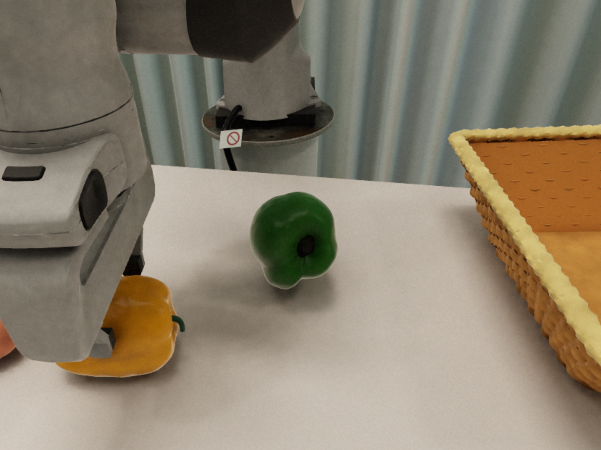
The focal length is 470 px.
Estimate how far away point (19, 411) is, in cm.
37.0
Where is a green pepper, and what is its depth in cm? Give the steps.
Location: (292, 218)
Edge pixels: (277, 196), (310, 278)
Size in the image = √((310 − 277)² + (278 − 196)²) = 88 px
Physical size ≈ 8.0 cm
Depth = focal length × physical size / size in the image = 470 × 8.0 / 88 = 42.7 cm
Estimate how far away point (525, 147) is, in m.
0.49
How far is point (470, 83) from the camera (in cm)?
163.9
